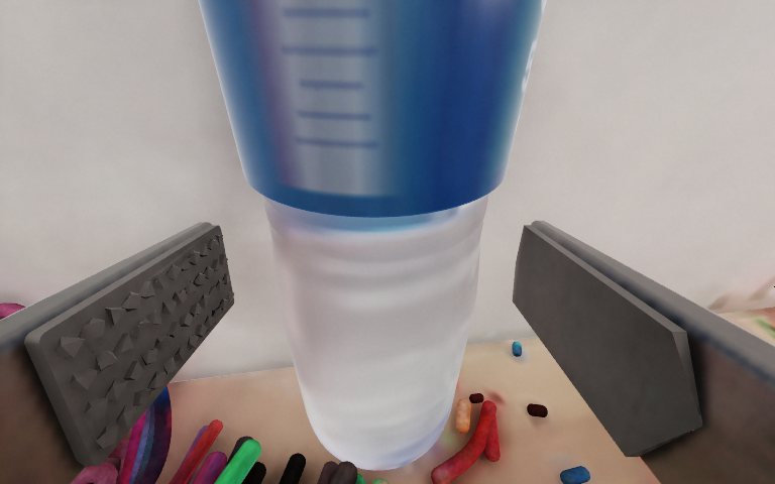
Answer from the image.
- Looking at the wrist camera feed, what's the up/down separation between the spot at pixel (227,410) and the gripper's pointing line? Report lengths in centimeters.
- 8.0 cm down
- How far in the gripper's pointing direction does the spot at pixel (549,418) lie beyond the fingertips? Report lengths in centimeters.
- Roughly 1.8 cm
- how far forward along the approach axis is the spot at pixel (447,447) relative to the finger tips
Report lengths in centimeters.
- Roughly 0.7 cm
- Along the approach direction, how far is the spot at pixel (227,410) past the fingertips? Report lengths in centimeters.
- Roughly 2.2 cm
- Does the direction the gripper faces take it within 4.7 cm of the spot at pixel (447,447)? (yes/no)
- No
- Up or down in the image to point at the spot at pixel (549,418)?
- Down
